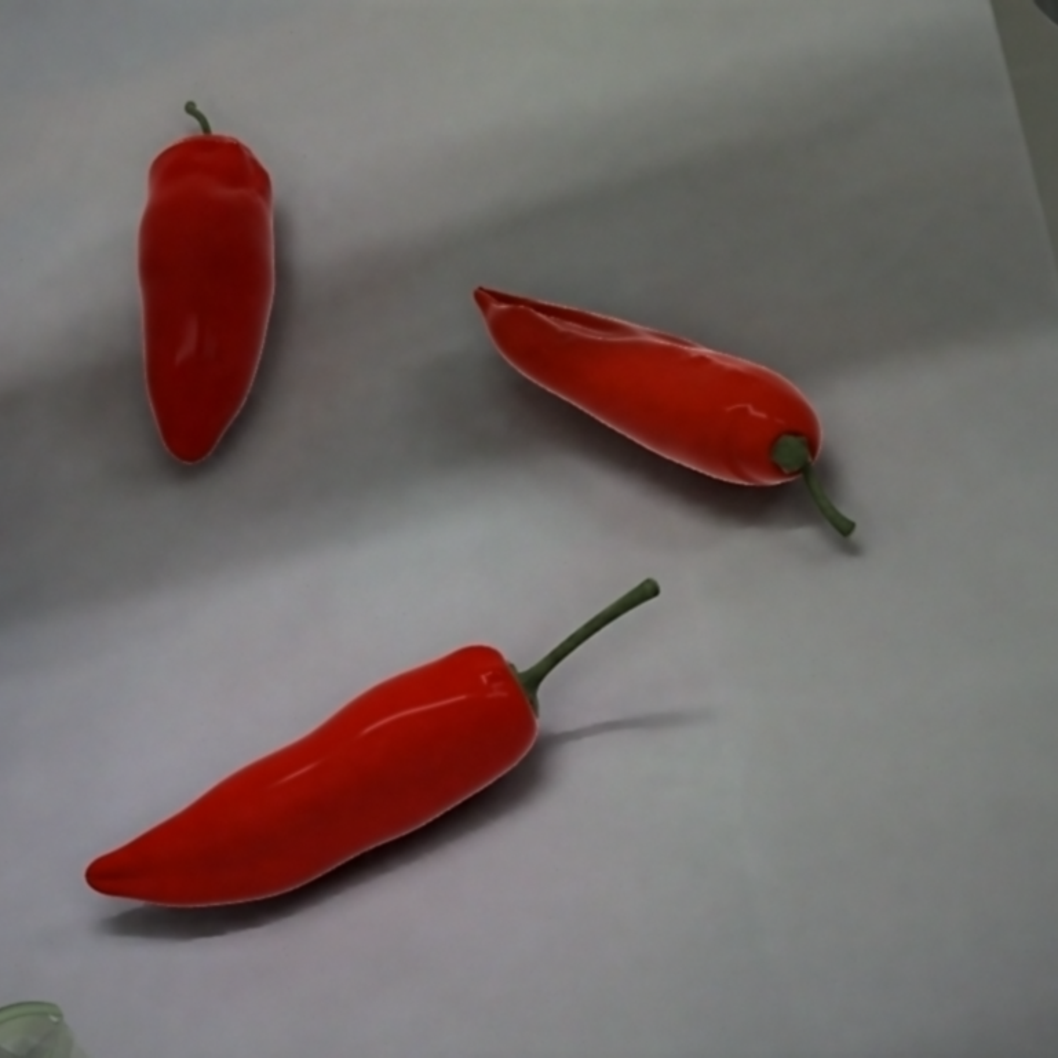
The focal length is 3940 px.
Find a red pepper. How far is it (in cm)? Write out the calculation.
Position in the image: (379, 741)
Edge pixels: (352, 700), (427, 822)
Apparent size = sqrt((427 - 352)^2 + (822 - 700)^2) = 143 px
Actual size: about 4.0 cm
Distance = focal length * actual size / apparent size = 3940 * 4.0 / 143 = 110.2 cm
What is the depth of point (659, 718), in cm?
109.3
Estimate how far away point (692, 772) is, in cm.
107.6
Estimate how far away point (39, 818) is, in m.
1.130
